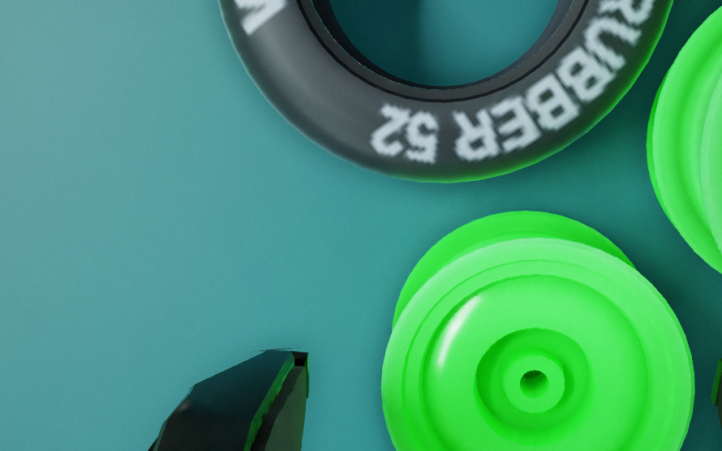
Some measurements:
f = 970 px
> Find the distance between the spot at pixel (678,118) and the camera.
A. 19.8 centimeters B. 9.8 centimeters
B
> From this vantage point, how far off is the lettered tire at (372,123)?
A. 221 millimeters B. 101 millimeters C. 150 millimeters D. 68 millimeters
B
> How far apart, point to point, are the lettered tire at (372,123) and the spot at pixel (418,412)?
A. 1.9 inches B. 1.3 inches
B
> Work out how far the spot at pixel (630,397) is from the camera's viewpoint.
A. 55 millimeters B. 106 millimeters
B
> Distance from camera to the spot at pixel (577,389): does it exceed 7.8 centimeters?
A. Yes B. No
A
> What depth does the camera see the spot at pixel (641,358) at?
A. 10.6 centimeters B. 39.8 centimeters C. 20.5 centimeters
A
